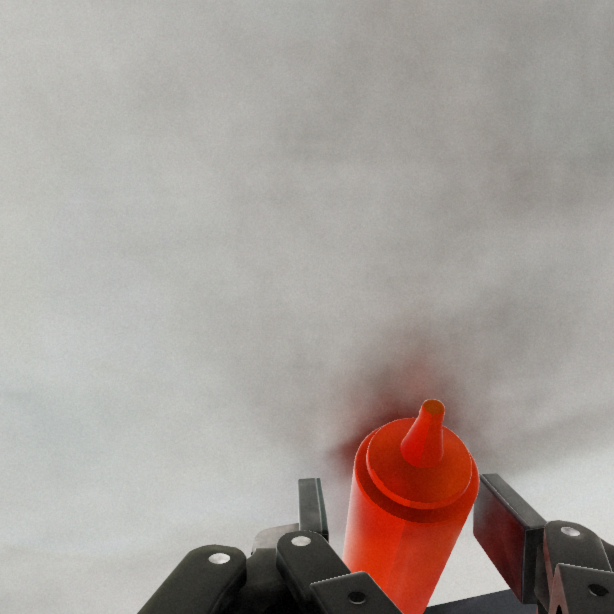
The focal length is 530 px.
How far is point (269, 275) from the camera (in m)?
0.121
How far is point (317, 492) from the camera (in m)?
0.155
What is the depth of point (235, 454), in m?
0.171
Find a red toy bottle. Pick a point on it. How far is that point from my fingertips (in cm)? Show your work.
Where the fingertips would meet: pixel (398, 496), depth ≈ 17.1 cm
Red toy bottle: pixel (437, 478), depth ≈ 13.8 cm
Ahead = object depth - fingertip depth = 13.8 - 17.1 = -3.3 cm
Right of the fingertips ≈ 0.5 cm
Down from the fingertips ≈ -1.2 cm
Distance = sqrt(ahead^2 + right^2 + down^2) = sqrt((-3.3)^2 + 0.5^2 + (-1.2)^2) = 3.5 cm
